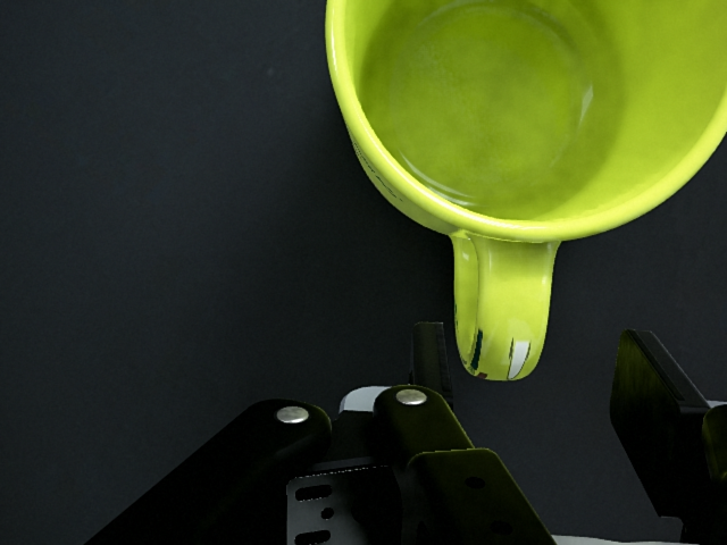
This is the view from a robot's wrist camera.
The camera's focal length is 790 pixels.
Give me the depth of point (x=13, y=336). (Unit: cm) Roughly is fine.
I'd say 26 centimeters.
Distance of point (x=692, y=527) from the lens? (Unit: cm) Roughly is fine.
I'd estimate 13 centimeters.
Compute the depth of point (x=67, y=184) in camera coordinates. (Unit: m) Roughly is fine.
Estimated at 0.26 meters.
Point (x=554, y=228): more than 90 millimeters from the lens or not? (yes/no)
Yes
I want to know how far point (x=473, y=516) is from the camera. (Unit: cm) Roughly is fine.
9 centimeters or so.
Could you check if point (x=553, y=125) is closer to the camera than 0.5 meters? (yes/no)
Yes
